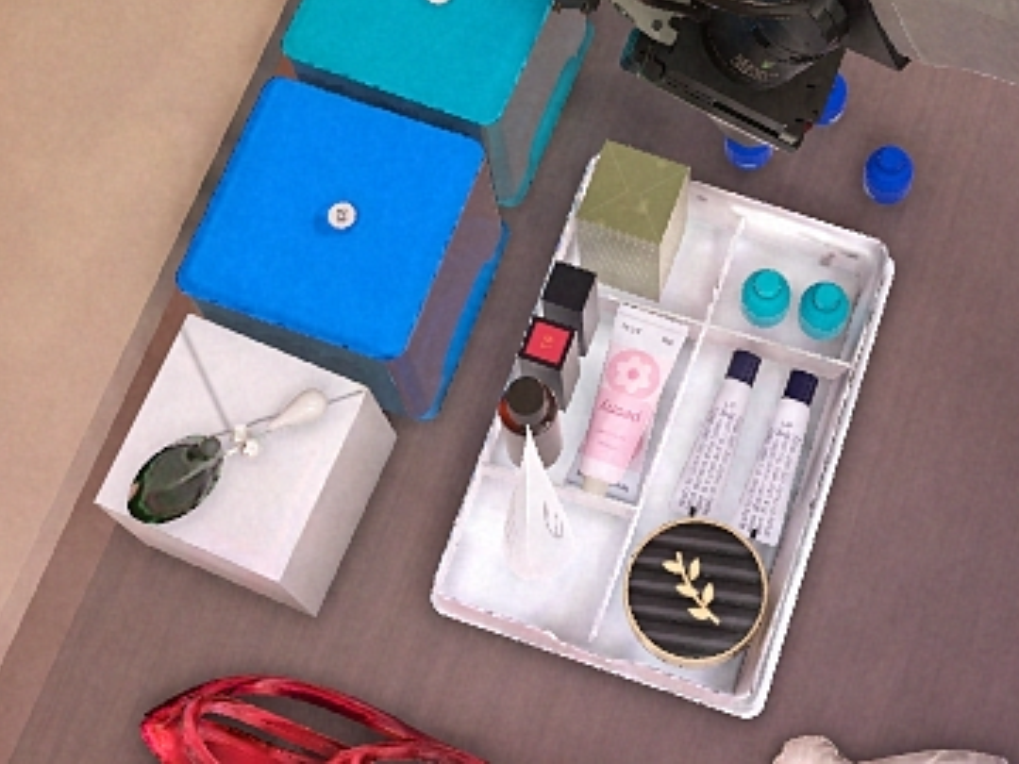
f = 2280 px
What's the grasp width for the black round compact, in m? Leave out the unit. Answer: 0.072
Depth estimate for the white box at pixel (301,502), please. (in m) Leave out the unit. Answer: 1.084
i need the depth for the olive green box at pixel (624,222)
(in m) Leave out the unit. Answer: 1.138
